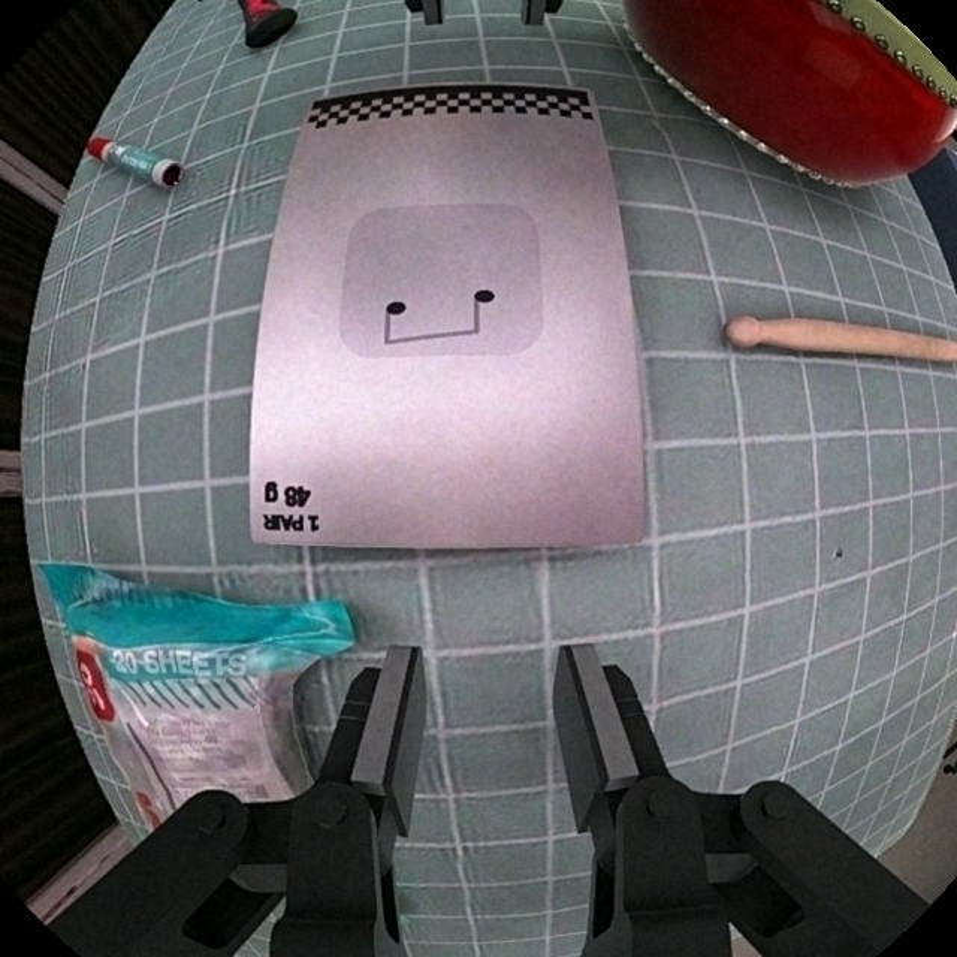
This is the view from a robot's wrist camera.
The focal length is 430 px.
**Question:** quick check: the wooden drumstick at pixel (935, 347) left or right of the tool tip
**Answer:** right

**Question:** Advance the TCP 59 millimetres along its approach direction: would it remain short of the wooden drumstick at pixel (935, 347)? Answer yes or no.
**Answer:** yes

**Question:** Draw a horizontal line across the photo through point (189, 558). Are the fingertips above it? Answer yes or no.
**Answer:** no

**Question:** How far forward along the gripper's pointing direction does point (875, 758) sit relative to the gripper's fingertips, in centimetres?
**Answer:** 2.1 centimetres

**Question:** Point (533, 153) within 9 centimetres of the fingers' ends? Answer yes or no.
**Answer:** no

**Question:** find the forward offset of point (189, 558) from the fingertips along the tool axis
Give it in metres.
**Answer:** 0.074 metres

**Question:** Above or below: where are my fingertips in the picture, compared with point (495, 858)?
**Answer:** above

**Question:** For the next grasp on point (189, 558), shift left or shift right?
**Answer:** left

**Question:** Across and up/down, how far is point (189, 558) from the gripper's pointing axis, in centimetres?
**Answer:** left: 13.3 centimetres, down: 1.4 centimetres

